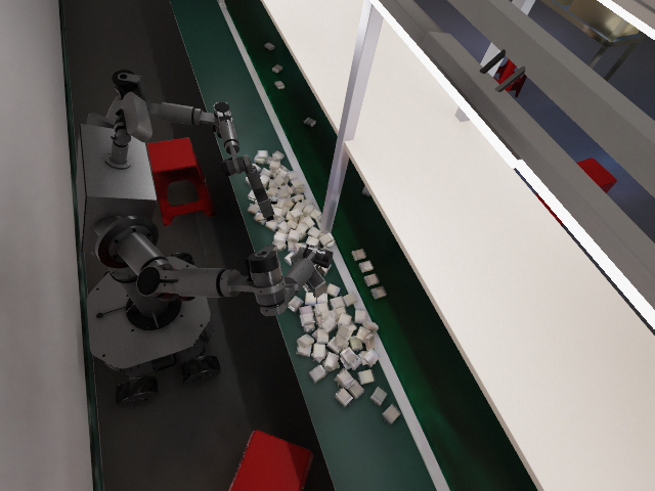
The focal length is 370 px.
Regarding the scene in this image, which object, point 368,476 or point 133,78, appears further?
point 133,78

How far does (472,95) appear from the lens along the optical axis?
54.6 centimetres

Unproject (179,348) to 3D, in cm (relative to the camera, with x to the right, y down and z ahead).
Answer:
(-68.0, 47.3, 170.0)

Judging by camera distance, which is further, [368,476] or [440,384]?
[440,384]

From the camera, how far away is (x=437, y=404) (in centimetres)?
128.7

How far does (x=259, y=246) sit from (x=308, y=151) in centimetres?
62.0

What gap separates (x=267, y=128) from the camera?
1.946 metres

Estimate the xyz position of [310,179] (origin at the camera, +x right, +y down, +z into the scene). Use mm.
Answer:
(-82, -319, 1787)

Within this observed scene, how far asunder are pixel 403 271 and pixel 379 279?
12.0cm

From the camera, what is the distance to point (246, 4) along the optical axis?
2619mm

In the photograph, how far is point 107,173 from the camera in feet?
3.348

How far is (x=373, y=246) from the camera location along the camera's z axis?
1.620 meters

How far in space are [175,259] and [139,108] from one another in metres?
1.111

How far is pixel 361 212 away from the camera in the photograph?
1.716 metres

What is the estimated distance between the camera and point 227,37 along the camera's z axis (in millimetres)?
2364

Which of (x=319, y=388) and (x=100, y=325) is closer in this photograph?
(x=319, y=388)

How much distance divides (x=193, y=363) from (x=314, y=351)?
2.641 feet
